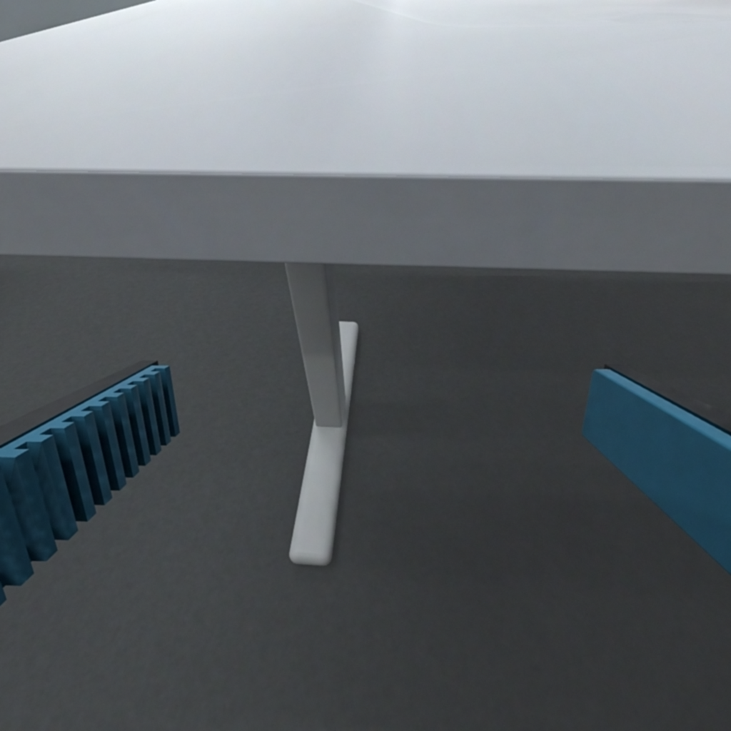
| Vertical end effector aim correction toward point x=577, y=192 (wrist cam) | Up. |
| end-effector offset to point x=505, y=120 | 37 mm right; 67 mm up; 51 mm forward. |
| claw tip to point x=300, y=51 distance | 191 mm. |
| point x=577, y=192 forward offset from the jaw tips along the approach axis | 19 mm. |
| point x=577, y=192 left-right relation to gripper | Right. |
